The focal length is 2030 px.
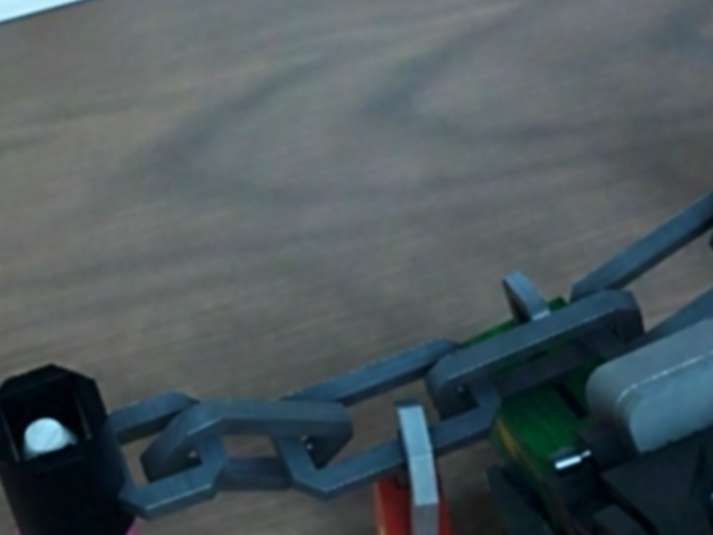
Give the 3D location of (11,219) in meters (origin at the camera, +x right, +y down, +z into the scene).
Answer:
(-0.126, -0.017, 0.742)

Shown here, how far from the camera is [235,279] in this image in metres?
0.72

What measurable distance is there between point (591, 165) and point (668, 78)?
5.1 cm

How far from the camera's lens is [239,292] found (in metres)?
0.71

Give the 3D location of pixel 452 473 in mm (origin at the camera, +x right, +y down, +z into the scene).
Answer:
(31, 67, 662)

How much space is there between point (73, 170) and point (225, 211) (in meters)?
0.06

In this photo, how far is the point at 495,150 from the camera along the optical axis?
745 mm

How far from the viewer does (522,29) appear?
2.564 feet

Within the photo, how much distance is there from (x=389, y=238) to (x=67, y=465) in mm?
305

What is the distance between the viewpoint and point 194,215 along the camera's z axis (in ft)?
2.42

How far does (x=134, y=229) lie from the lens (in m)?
0.73

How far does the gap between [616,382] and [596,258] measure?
11.51 inches

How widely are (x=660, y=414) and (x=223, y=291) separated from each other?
0.32 m

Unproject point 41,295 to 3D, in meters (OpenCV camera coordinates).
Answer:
(-0.111, 0.010, 0.720)

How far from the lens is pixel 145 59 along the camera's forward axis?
0.79 meters

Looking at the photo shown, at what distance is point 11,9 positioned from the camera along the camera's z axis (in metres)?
0.80

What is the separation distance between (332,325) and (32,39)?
0.619ft

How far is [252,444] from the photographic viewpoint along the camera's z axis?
675 millimetres
